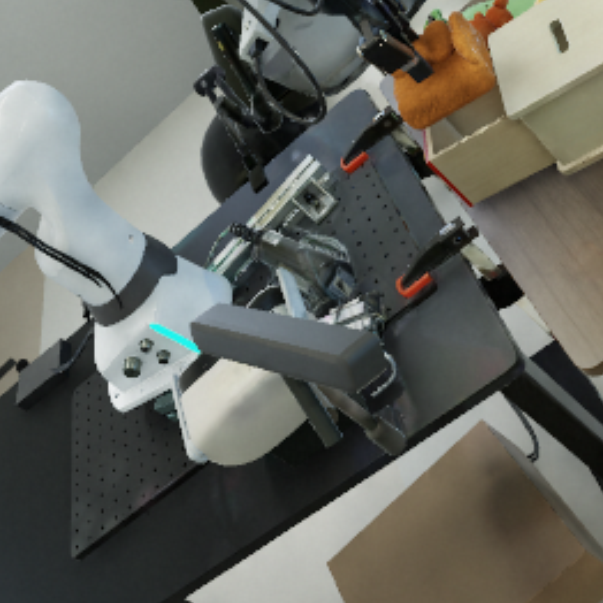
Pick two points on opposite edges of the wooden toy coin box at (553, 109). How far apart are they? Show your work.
Physical size ≈ 18.1 cm
Edge pixels: (508, 23), (583, 167)
Size in the image = sqrt((583 - 508)^2 + (167 - 23)^2) = 162 px
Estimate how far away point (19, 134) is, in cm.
93.8
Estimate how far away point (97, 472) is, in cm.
120.9
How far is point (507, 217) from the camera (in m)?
0.96
